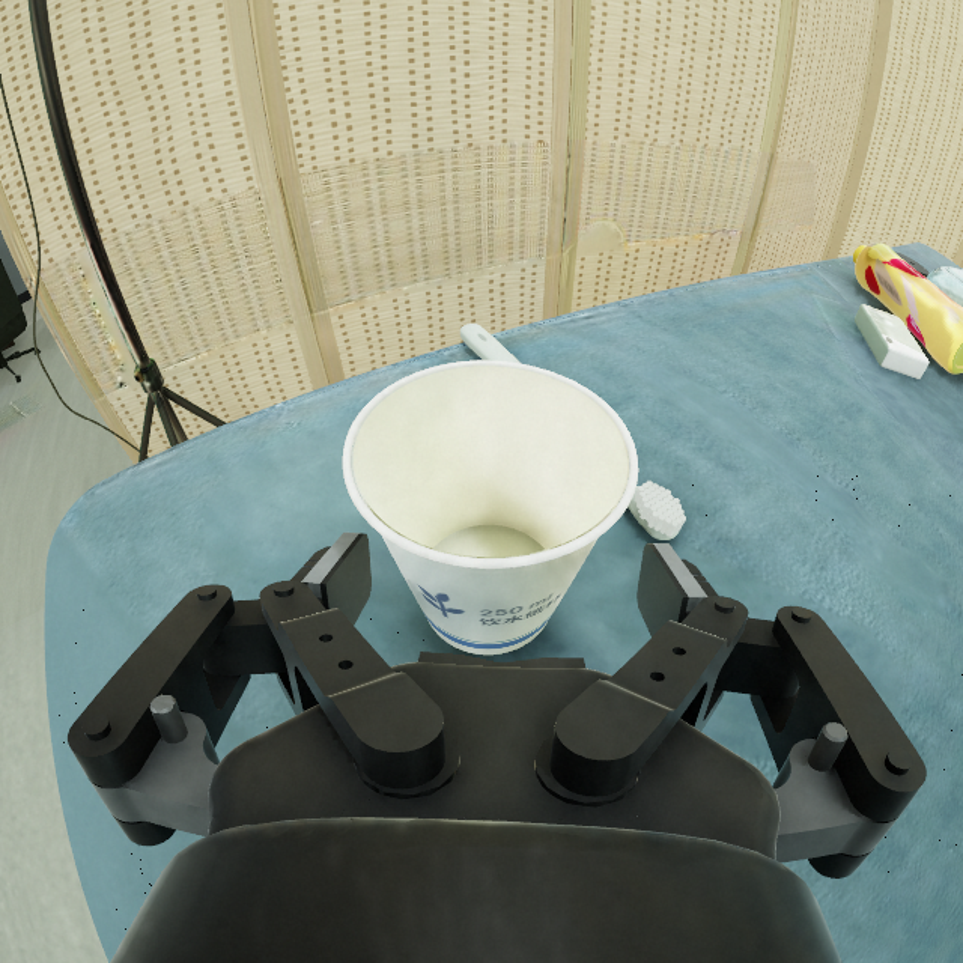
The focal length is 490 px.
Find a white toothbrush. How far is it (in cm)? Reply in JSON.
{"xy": [661, 524], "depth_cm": 19.7}
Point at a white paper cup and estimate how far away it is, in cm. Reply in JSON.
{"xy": [513, 461], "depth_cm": 17.2}
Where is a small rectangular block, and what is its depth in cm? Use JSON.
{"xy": [900, 342], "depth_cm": 29.5}
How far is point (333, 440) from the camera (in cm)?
24.6
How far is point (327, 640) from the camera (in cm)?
8.1
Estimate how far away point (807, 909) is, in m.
0.021
